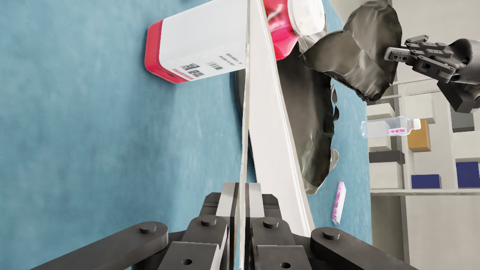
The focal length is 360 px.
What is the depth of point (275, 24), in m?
0.306
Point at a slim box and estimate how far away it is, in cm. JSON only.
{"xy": [337, 216], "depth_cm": 83.9}
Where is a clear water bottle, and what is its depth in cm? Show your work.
Position in the image: (380, 131)
Endpoints: (386, 118), (388, 136)
Size in pixels = √((388 - 386)² + (136 - 118)²) = 18 px
True size ≈ 5.8 cm
Distance from the camera = focal length · true size / size in pixels = 360 · 5.8 / 18 = 116.0 cm
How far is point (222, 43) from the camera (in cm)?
32.6
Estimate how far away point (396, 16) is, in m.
0.567
